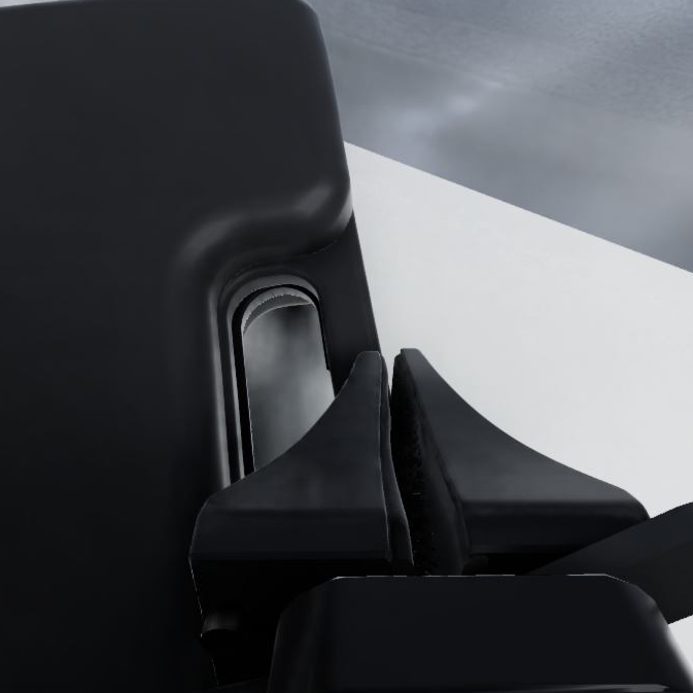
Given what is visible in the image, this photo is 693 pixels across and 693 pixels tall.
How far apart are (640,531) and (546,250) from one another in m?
0.154

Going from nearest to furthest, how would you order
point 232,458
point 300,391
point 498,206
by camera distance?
point 232,458, point 300,391, point 498,206

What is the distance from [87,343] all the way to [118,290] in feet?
0.043

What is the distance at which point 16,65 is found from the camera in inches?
5.35

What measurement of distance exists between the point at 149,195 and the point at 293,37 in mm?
60

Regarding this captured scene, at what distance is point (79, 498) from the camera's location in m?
0.102

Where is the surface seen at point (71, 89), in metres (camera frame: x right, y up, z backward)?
(-0.071, 0.066, -0.133)

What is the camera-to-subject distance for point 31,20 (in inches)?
5.56

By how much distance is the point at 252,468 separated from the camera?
0.430 ft

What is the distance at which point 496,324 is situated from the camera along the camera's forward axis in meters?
0.171

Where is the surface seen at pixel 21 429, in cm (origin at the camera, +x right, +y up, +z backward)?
(-6.5, -1.6, -10.6)

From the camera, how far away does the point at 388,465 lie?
71 mm

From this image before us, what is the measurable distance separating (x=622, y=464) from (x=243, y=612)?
14.1cm

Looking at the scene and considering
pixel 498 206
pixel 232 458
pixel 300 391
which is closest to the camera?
pixel 232 458

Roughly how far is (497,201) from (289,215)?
0.096m

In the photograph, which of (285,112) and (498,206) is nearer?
(285,112)

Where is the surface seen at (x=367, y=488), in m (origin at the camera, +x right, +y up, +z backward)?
(0.002, -0.017, -0.061)

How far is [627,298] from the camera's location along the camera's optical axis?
17.3cm

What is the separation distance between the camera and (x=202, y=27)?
0.458 ft

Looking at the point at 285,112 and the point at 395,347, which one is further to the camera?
the point at 395,347

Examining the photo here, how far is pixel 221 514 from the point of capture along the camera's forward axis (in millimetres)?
55

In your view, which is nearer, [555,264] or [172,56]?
[172,56]
